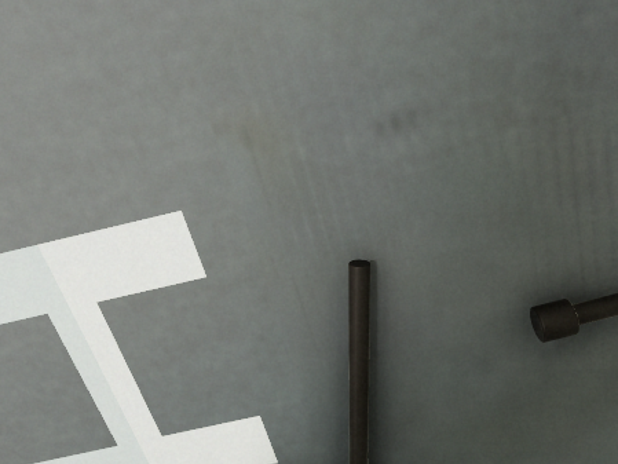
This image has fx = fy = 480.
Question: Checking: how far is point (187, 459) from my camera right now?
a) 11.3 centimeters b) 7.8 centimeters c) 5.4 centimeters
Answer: b

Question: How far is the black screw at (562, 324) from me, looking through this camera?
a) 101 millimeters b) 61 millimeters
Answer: b

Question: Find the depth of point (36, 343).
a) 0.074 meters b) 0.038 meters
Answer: a

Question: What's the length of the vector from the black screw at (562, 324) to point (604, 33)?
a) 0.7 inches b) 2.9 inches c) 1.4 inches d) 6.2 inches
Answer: c

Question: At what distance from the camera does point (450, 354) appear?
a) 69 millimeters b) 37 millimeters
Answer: a

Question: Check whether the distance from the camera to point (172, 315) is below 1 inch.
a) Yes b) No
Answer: b

